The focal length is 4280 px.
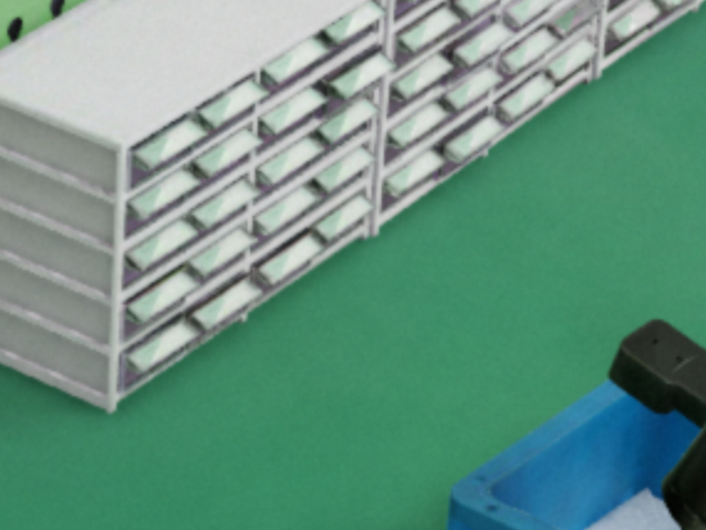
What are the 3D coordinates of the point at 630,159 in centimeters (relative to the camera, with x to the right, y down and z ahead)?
(22.3, -8.5, 346.0)

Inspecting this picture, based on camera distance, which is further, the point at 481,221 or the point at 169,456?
the point at 481,221

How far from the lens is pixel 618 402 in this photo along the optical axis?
2.95 meters

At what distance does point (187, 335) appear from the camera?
10.215 ft

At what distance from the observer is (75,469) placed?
9.931 feet

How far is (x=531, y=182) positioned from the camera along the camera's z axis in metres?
3.42

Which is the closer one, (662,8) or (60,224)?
(60,224)

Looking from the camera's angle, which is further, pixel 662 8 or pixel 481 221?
pixel 662 8

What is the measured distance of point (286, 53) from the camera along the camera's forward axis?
123.25 inches

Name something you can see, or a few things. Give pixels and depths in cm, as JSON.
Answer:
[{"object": "white drawer cabinet", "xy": [80, 216], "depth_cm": 303.4}]

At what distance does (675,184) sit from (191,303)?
19.12 inches

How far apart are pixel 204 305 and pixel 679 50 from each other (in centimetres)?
65.6

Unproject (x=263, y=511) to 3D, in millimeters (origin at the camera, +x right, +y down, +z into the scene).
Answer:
(-62, 172, 2995)

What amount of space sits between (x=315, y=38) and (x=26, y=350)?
1.030 ft

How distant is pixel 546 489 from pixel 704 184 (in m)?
0.59

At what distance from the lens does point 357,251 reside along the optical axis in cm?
331.1

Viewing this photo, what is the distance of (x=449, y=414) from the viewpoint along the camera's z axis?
10.226 feet

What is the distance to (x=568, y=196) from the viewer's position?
11.163 feet
